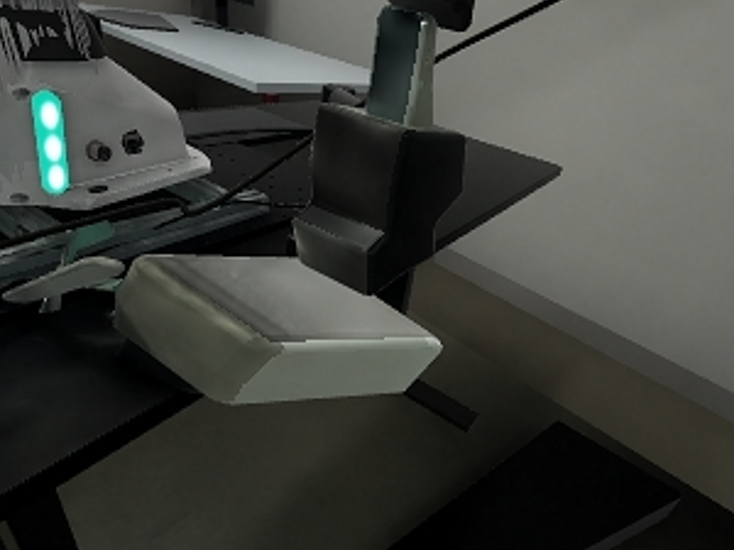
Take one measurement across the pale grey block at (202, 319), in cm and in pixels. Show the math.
True span ≈ 25.3 cm
Edge pixels: (24, 283), (428, 365)
Apparent span = √((428 - 24)² + (365 - 283)²) = 412 px
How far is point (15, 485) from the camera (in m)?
0.227
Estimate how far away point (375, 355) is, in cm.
25.4
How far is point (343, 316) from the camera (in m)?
0.247
